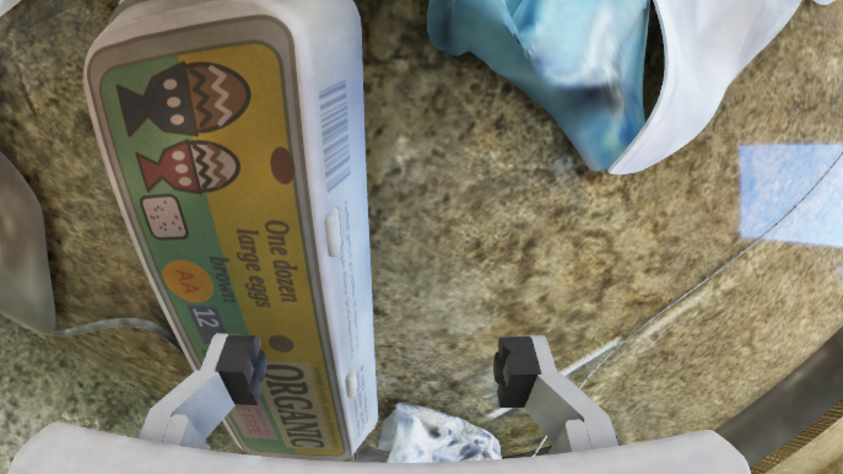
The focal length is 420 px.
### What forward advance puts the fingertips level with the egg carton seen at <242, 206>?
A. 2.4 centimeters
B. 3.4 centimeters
B

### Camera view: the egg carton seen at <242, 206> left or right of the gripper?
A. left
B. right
A

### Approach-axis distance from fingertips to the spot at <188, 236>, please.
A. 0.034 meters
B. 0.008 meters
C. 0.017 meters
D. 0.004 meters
A

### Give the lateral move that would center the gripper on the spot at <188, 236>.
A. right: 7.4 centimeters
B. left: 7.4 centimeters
B

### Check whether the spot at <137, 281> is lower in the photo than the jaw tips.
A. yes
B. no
B

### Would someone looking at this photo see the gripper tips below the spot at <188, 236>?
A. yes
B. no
A

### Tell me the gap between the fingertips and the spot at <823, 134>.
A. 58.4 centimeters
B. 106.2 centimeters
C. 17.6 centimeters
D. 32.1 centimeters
D

